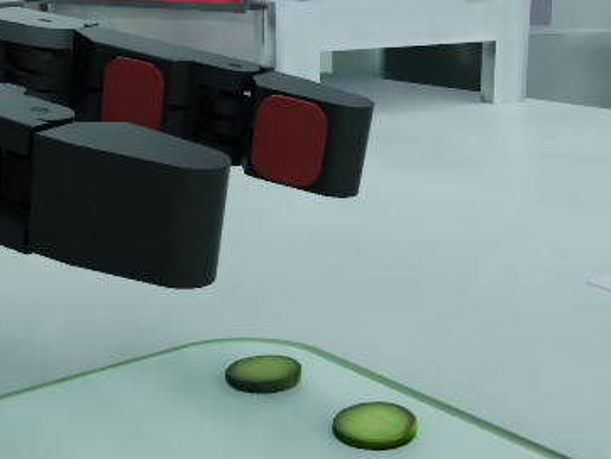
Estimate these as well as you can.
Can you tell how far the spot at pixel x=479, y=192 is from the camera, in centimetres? 81.7cm.
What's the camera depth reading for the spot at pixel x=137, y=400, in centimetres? 40.5cm.
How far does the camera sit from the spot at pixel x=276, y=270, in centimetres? 60.7cm.
